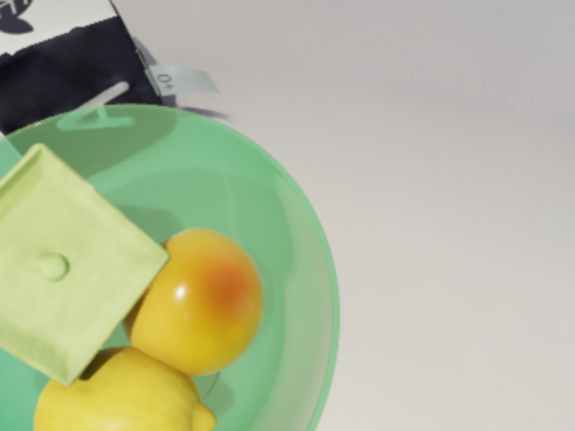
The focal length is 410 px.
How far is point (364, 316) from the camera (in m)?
0.199
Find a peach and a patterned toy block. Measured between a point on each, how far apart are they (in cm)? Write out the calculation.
Peach: at (187, 328), depth ≈ 14.0 cm
Patterned toy block: at (27, 44), depth ≈ 17.5 cm
Difference across the image ≈ 13.9 cm
Depth difference = 17.5 − 14.0 = 3.5 cm
Distance = √(difference across the image² + depth difference²) = √(13.9² + 3.5²) = 14.3 cm
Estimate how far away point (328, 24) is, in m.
0.289
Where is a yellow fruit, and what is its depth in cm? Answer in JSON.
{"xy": [145, 428], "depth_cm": 13.1}
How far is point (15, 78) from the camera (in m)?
0.181
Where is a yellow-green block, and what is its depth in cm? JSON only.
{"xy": [65, 259], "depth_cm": 12.6}
